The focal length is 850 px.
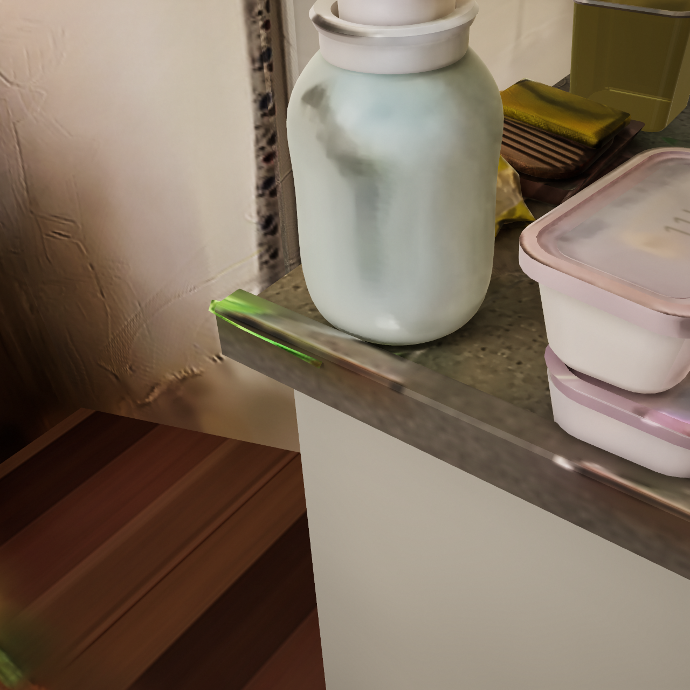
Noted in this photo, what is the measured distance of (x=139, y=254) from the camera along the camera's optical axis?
1.635 m

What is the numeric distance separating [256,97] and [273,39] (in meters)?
0.096

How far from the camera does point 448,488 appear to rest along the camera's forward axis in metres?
0.677

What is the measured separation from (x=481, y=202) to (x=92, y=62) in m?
1.077

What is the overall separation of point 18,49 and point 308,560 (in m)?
1.038

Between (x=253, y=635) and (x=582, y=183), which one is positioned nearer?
(x=582, y=183)

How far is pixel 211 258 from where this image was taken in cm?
157.2

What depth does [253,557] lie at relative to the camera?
5.182ft

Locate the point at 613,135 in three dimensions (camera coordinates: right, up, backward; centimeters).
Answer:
(25.3, 19.7, -80.1)

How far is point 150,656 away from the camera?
4.681ft

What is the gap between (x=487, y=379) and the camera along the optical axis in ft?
1.916

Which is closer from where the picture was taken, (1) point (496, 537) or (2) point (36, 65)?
(1) point (496, 537)

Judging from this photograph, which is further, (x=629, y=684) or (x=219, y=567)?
(x=219, y=567)

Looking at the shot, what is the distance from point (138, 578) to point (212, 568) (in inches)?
5.33

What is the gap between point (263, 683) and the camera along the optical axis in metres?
1.379

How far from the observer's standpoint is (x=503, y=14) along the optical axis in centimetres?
107.5

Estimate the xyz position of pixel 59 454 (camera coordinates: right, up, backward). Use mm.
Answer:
(-611, -233, -1819)
